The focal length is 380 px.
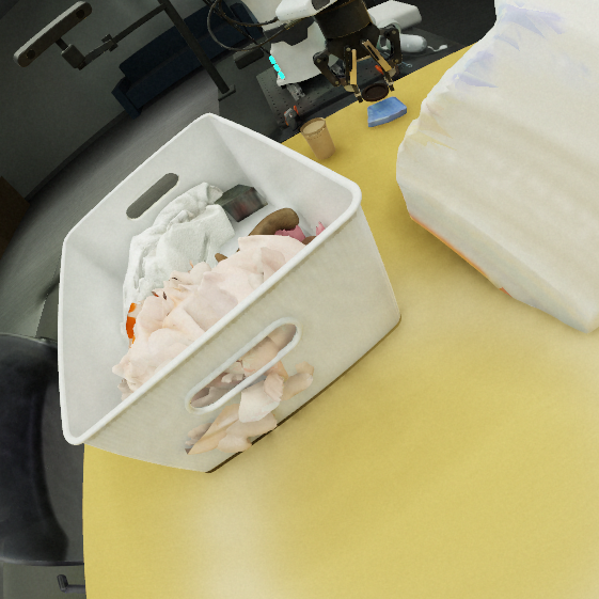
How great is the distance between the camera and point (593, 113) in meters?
0.158

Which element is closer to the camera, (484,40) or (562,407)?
(484,40)

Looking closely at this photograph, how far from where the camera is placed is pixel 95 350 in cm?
36.5

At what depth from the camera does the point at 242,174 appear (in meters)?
0.564

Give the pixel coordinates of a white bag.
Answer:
(540, 196)

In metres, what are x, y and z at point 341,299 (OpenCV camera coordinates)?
(0.031, 0.000, 0.282)

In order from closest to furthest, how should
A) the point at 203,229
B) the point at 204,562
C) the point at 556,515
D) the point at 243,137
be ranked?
the point at 556,515 → the point at 204,562 → the point at 243,137 → the point at 203,229

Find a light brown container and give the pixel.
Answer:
(320, 135)

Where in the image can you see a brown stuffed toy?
(272,219)

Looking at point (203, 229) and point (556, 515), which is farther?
point (203, 229)

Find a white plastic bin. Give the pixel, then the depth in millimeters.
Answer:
[344, 287], 276 millimeters

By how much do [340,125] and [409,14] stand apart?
516mm

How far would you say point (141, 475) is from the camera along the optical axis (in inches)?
15.30

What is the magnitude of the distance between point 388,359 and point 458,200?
0.155m

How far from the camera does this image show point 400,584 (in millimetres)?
228

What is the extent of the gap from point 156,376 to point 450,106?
264mm

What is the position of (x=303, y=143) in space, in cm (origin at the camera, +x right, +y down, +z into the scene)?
(0.8, -27.2, 62.6)

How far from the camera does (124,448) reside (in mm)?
262

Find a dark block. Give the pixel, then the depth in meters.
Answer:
(235, 198), 0.532 meters

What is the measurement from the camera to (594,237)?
0.669 feet

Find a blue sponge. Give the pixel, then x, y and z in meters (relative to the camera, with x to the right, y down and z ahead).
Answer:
(379, 113), at (0.132, -0.296, 0.552)

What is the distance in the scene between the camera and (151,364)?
30.3 cm

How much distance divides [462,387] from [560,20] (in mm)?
280
